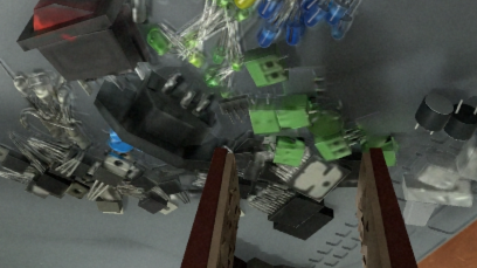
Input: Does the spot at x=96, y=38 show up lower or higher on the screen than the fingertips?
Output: higher
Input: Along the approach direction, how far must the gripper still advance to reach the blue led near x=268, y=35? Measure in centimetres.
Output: about 4.0 cm
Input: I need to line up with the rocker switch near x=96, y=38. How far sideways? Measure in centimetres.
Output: 6.4 cm left
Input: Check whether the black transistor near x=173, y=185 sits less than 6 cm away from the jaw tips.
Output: no
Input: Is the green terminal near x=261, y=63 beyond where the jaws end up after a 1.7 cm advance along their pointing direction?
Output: yes
